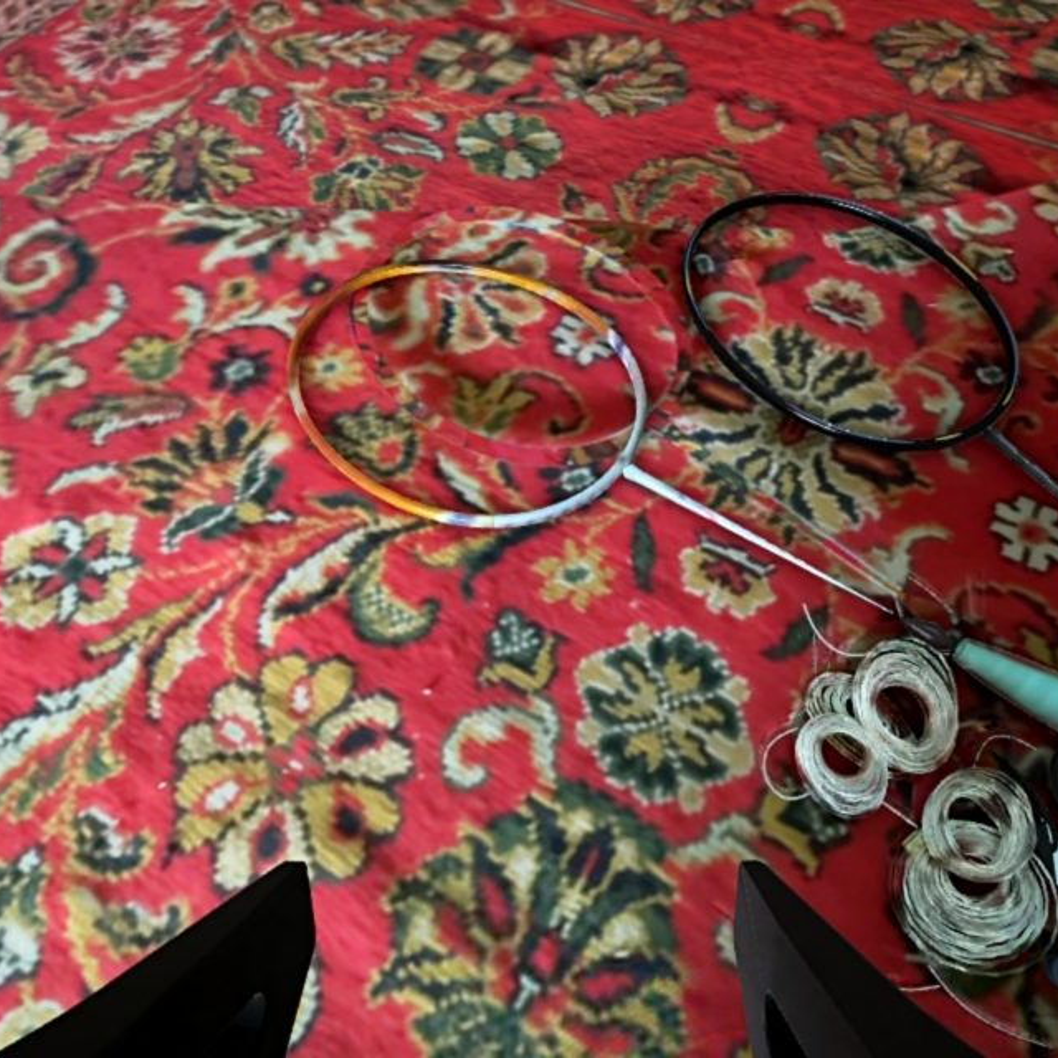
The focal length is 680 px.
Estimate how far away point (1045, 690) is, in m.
0.334
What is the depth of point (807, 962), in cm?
6.6
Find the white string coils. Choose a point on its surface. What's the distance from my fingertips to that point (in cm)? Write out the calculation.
Where the fingertips would meet: pixel (524, 896), depth ≈ 9.3 cm
White string coils: pixel (936, 832), depth ≈ 30.9 cm
Ahead = object depth - fingertip depth = 30.9 - 9.3 = 21.6 cm
Right of the fingertips ≈ 17.1 cm
Down from the fingertips ≈ 8.7 cm
Straight-line distance = sqrt(ahead^2 + right^2 + down^2) = sqrt(21.6^2 + 17.1^2 + 8.7^2) = 28.9 cm
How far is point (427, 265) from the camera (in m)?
0.490
